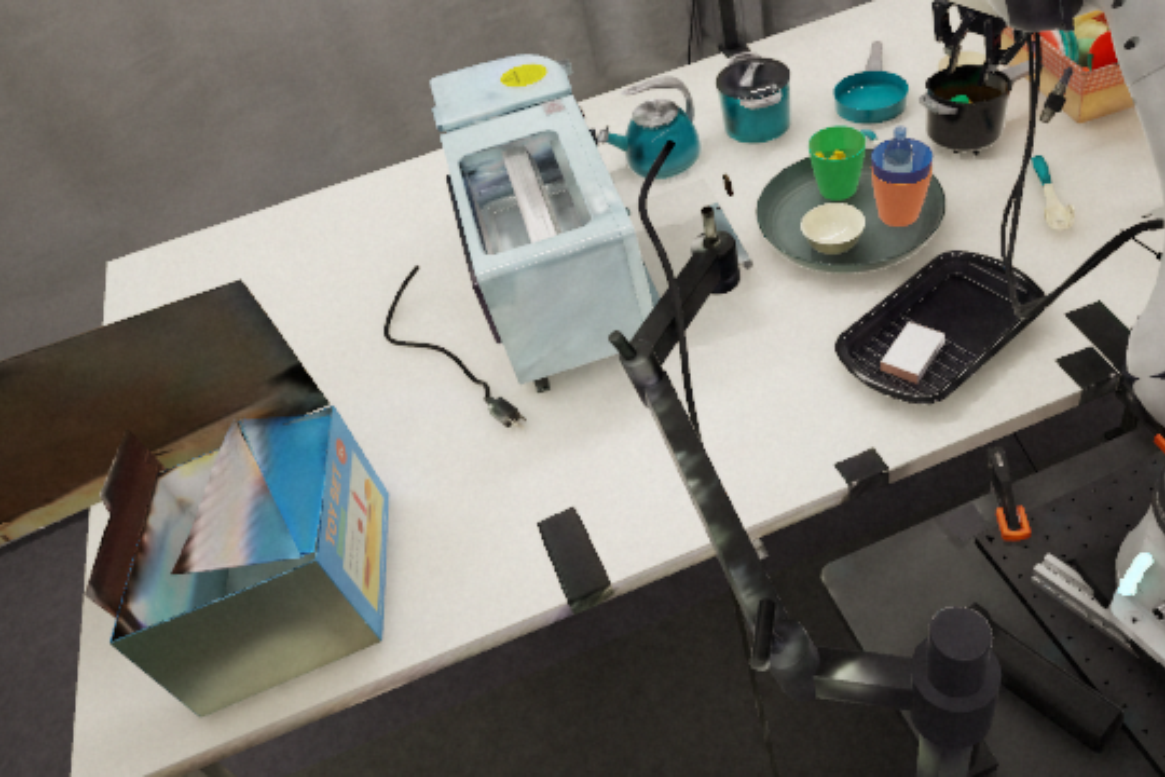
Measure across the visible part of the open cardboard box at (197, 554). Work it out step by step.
Physical span ≈ 38.8 cm
Edge pixels: (101, 326), (256, 694)
Span in pixels = √((256 − 101)² + (694 − 326)²) = 399 px
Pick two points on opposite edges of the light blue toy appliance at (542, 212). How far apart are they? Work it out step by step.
Physical span ≈ 19.1 cm
Edge pixels: (462, 245), (614, 184)
Span in pixels = √((614 − 462)² + (245 − 184)²) = 164 px
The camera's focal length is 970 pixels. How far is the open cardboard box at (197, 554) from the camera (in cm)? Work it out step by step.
Depth = focal length × physical span ÷ span in pixels = 970 × 38.8 ÷ 399 = 94.3 cm
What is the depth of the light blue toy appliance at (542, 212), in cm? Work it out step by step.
Depth = focal length × physical span ÷ span in pixels = 970 × 19.1 ÷ 164 = 113.0 cm
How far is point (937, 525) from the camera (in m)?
1.041
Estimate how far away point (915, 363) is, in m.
1.116
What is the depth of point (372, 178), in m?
1.585
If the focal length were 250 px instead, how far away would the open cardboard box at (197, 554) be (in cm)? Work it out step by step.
Depth = focal length × physical span ÷ span in pixels = 250 × 38.8 ÷ 399 = 24.3 cm
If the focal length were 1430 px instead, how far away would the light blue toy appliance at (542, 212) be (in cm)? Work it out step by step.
Depth = focal length × physical span ÷ span in pixels = 1430 × 19.1 ÷ 164 = 166.5 cm
